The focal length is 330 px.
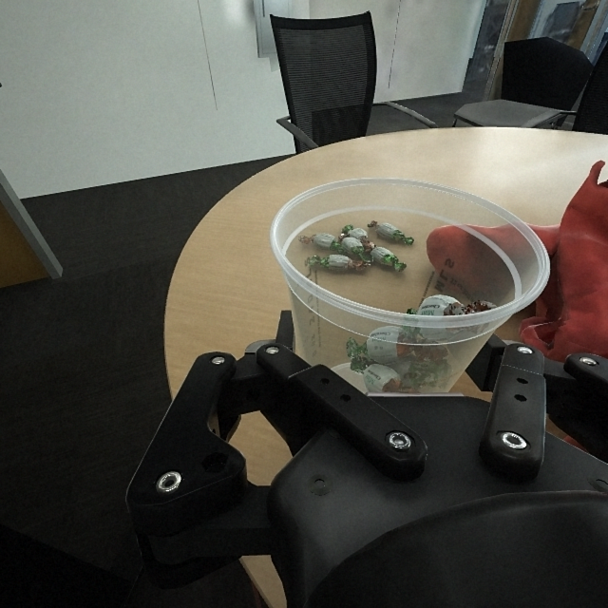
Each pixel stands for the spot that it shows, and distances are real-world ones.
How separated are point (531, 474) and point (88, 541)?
3.491ft

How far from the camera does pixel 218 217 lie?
17.95 inches

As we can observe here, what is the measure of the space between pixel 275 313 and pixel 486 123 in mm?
1569

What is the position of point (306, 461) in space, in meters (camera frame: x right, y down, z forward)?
(0.001, 0.036, 0.076)

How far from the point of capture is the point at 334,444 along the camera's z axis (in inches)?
3.19

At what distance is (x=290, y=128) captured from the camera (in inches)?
46.92

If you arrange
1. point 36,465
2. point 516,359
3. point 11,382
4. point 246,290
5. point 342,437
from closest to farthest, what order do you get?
point 342,437, point 516,359, point 246,290, point 36,465, point 11,382

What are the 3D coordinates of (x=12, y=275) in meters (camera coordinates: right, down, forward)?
(-1.374, -0.132, 1.551)

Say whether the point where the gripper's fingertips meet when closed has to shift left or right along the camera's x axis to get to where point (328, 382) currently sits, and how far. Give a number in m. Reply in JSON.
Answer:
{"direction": "left", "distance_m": 0.027}

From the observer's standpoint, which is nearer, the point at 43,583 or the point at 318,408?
the point at 318,408

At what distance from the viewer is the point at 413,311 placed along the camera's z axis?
17.3 cm

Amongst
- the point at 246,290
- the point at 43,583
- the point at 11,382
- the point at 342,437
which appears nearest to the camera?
the point at 342,437

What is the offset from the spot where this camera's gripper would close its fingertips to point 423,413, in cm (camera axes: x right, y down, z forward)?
(-0.1, 2.2, -8.2)

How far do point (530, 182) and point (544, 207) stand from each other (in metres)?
0.082

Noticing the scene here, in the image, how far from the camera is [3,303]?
1485 mm

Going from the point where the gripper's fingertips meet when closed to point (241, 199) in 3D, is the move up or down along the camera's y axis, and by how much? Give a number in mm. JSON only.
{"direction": "up", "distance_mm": 167}

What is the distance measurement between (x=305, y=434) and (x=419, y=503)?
42 millimetres

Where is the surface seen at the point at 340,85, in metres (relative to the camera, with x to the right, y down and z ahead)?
(0.152, -0.906, 1.366)

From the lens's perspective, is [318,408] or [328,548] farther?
[318,408]

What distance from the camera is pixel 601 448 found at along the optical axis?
10.3cm

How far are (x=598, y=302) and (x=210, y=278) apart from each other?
0.316 metres

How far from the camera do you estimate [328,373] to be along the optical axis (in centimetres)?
9.7

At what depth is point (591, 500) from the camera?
39 mm

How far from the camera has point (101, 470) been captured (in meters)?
0.916

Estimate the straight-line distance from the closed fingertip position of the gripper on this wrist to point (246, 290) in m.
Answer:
0.187

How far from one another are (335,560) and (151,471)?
4.2 cm
